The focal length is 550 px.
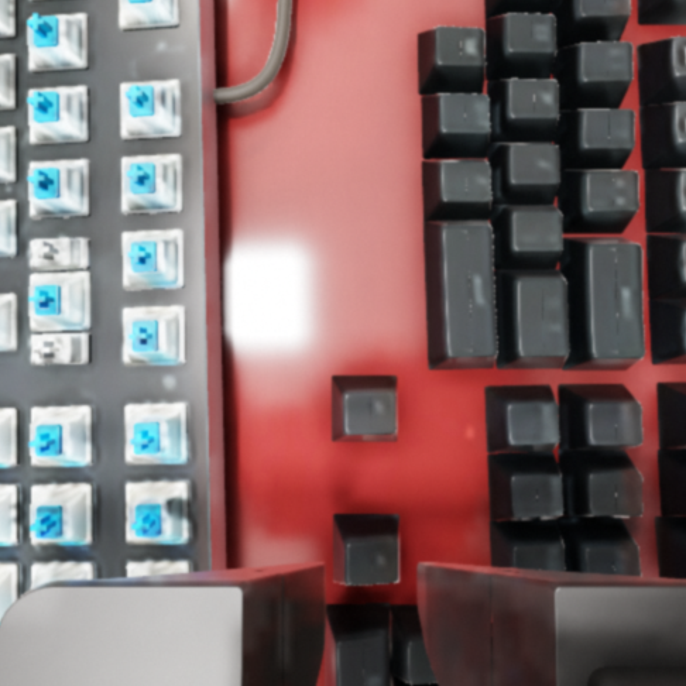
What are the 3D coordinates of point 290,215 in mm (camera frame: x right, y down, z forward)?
(-15, -37, 156)

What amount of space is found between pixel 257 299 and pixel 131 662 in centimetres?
10.2

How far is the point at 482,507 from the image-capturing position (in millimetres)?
156

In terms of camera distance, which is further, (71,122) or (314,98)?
(314,98)

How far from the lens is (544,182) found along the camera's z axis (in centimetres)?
14.6

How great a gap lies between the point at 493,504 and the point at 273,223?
9.9cm

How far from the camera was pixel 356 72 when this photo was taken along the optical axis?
0.507ft

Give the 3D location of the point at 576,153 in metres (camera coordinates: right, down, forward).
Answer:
(0.063, -0.051, 0.146)

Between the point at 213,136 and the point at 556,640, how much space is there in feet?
0.450

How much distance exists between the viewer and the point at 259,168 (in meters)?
0.156

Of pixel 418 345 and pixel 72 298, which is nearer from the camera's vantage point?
pixel 72 298

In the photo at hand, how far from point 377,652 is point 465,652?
0.058 m

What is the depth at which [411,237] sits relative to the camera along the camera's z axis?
0.155 m

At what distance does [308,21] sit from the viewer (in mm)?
155

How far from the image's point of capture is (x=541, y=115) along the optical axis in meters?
0.145

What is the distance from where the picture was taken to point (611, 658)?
0.067 metres
